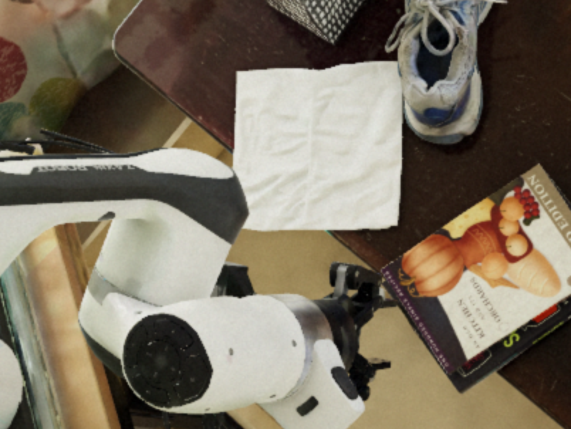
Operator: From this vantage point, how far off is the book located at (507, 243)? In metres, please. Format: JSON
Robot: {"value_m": 1.11}
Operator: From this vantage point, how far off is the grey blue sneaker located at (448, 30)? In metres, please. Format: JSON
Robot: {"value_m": 1.14}
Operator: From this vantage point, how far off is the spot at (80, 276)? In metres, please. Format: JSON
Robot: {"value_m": 1.36}
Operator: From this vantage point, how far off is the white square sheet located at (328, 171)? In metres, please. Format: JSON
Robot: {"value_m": 1.25}
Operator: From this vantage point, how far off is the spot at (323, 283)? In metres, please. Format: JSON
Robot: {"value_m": 1.52}
